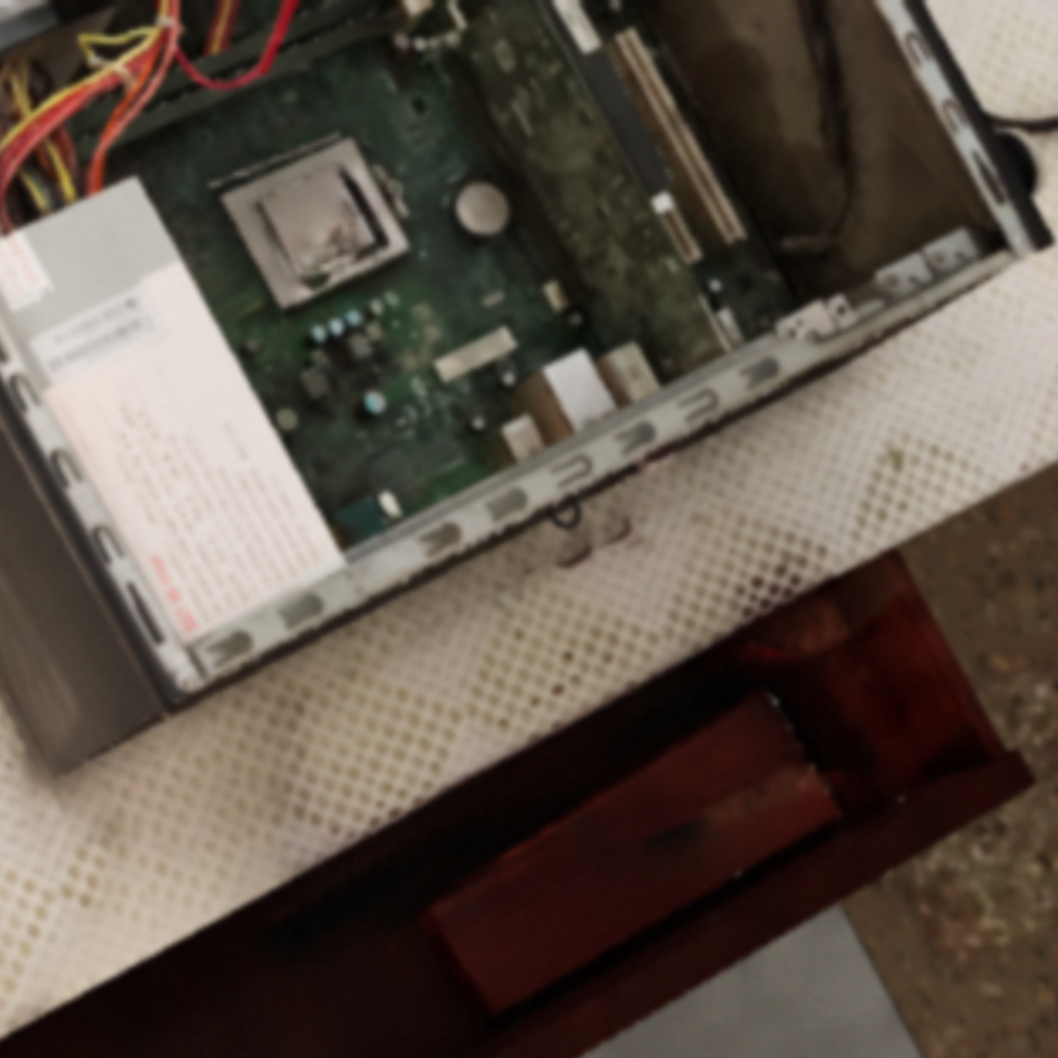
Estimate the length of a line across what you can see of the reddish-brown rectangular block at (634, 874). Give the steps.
Actual size ~ 5.2 cm
Endpoints: (590, 798), (661, 919)
Apparent size = sqrt((661 - 590)**2 + (919 - 798)**2) = 140 px
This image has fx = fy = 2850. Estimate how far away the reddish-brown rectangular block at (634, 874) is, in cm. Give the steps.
Distance = focal length * actual size / apparent size = 2850 * 5.2 / 140 = 105.9 cm
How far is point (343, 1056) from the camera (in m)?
1.029
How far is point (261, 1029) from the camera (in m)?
1.022
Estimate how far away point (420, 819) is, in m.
1.054
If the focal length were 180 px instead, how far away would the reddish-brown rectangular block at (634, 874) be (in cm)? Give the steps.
Distance = focal length * actual size / apparent size = 180 * 5.2 / 140 = 6.7 cm
